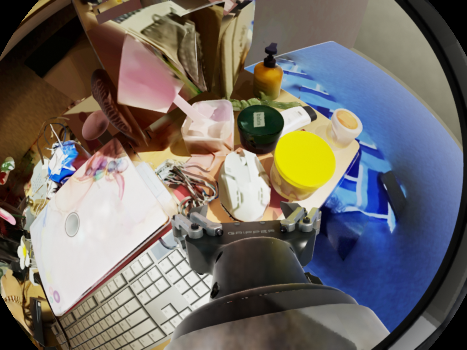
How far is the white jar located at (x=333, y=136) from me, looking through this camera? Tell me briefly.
The depth is 32.3 centimetres.
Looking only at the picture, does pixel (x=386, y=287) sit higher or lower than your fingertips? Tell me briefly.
In the picture, pixel (x=386, y=287) appears lower than the fingertips.
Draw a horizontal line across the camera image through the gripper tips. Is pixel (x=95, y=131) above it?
Yes.
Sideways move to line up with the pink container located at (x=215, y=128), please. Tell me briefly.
Something like 4.6 centimetres left.
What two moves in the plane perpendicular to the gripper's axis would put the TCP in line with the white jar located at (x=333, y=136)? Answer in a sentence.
It's 19.1 centimetres right and 10.1 centimetres up in the gripper's frame.
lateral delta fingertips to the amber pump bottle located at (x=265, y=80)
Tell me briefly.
5.5 centimetres right or so.
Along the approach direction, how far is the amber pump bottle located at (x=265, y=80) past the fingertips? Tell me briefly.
14.4 centimetres or so.
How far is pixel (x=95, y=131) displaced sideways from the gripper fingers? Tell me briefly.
Estimate: 29.9 centimetres left.
